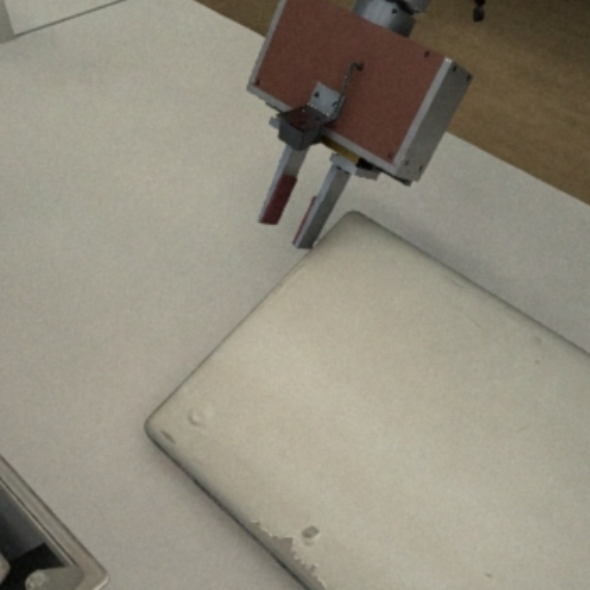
[request] How far off is the silver closed laptop at 418,387 from whoever took this picture?
[1] 829 mm
[2] 460 mm
[3] 255 mm
[reply] 2
[request] Based on this photo, what's the distance between point 262,563 and the silver closed laptop at 418,387?
[1] 72 mm
[2] 164 mm
[3] 109 mm
[reply] 2
[request] What's the distance from my viewpoint to point 262,563?
[1] 4208 mm
[2] 934 mm
[3] 440 mm
[4] 1983 mm
[reply] 3
[request] Guess how far point 513,489 is from the lens.
[1] 412 mm
[2] 745 mm
[reply] 1
[request] Give me the depth of point 327,323.
[1] 501 mm
[2] 238 mm
[3] 113 mm
[4] 1056 mm
[reply] 1
[request] What is the depth value of point 328,139?
[1] 797 mm
[2] 198 mm
[3] 315 mm
[4] 501 mm
[reply] 4
[request] Point 281,227 or point 239,528: which one is nearer the camera?
[1] point 281,227
[2] point 239,528
[reply] 2
